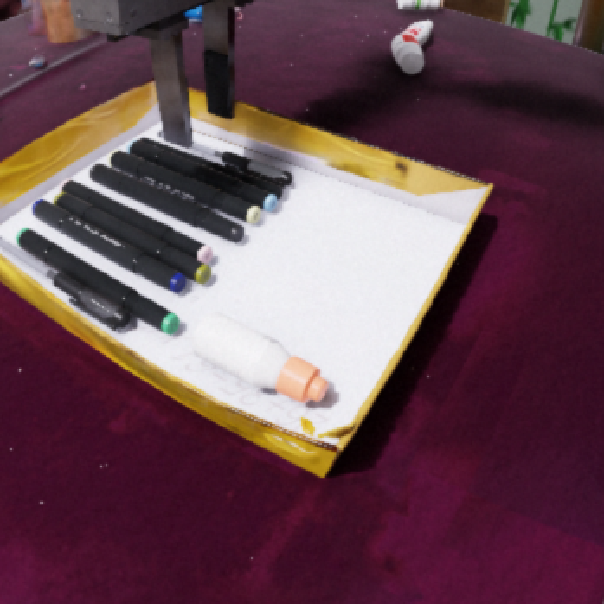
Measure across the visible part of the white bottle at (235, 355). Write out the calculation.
Actual size ≈ 2.7 cm
Opposite edges: (227, 373), (250, 327)
Size in the image = √((250 - 227)² + (373 - 327)²) = 51 px
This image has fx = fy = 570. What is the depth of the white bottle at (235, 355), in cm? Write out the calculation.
Distance = focal length · actual size / size in the image = 570 · 2.7 / 51 = 30.2 cm
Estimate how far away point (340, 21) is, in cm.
76.7
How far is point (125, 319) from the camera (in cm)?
31.0
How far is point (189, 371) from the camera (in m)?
0.30
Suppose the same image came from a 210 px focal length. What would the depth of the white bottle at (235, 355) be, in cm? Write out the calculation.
Distance = focal length · actual size / size in the image = 210 · 2.7 / 51 = 11.1 cm
